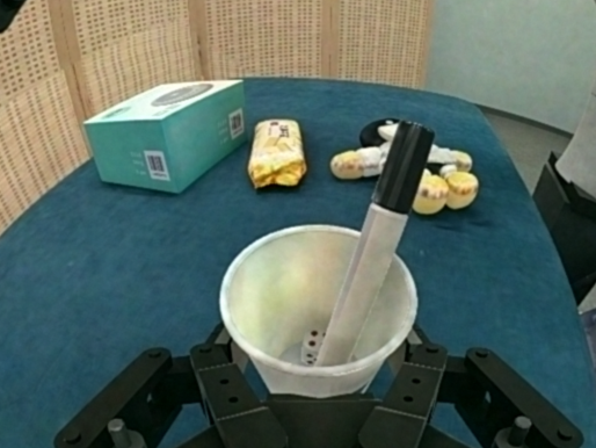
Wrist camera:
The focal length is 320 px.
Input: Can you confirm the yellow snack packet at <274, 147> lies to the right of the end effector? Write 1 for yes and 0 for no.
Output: 0
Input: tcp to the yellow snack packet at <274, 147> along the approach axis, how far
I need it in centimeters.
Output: 23.7 cm
